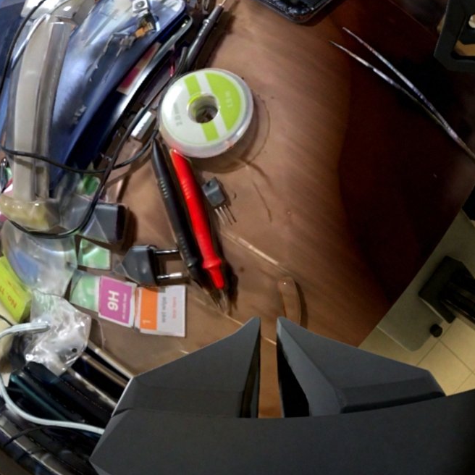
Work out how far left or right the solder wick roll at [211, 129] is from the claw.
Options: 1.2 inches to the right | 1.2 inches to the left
1.2 inches to the left

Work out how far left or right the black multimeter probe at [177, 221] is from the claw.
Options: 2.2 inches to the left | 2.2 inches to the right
2.2 inches to the left

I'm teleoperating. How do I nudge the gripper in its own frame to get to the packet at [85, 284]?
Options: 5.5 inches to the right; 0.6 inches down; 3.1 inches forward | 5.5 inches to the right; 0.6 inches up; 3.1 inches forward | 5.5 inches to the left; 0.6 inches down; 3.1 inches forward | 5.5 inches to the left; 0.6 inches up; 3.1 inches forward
5.5 inches to the left; 0.6 inches down; 3.1 inches forward

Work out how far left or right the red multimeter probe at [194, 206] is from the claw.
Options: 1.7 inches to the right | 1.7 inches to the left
1.7 inches to the left

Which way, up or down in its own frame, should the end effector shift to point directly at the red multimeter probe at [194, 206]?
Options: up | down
up

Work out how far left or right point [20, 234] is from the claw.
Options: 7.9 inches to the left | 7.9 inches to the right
7.9 inches to the left

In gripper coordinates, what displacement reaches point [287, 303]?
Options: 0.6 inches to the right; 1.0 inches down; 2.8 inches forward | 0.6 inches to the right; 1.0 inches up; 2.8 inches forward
0.6 inches to the right; 1.0 inches down; 2.8 inches forward

